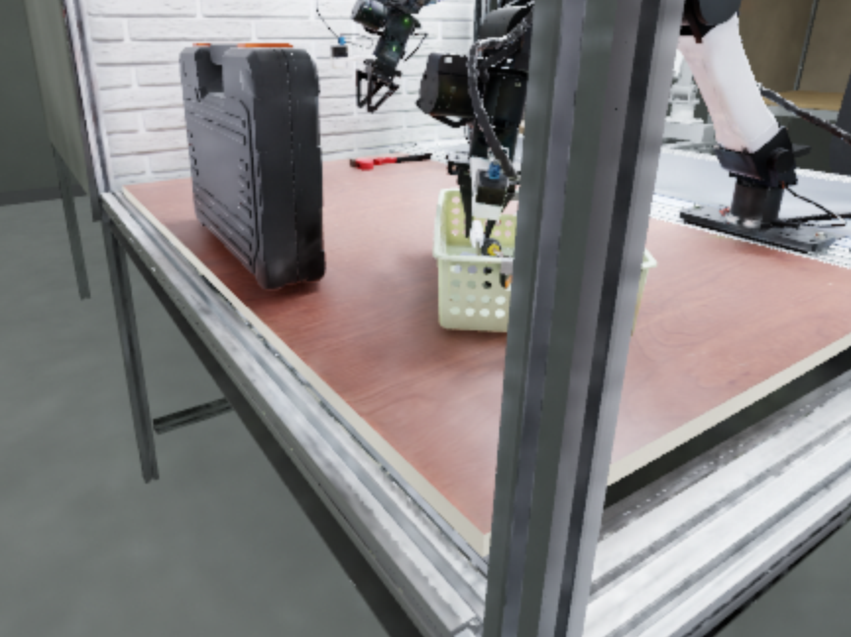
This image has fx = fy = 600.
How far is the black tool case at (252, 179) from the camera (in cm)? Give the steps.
Physical span ≈ 27.2 cm
Edge pixels: (248, 43), (256, 281)
Span in the image = √((256 − 248)² + (281 − 43)²) = 238 px
Distance from the camera = focal length × physical span / span in the image = 600 × 27.2 / 238 = 68.6 cm
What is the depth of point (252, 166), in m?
0.666
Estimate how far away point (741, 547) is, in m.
0.433
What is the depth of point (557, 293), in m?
0.216
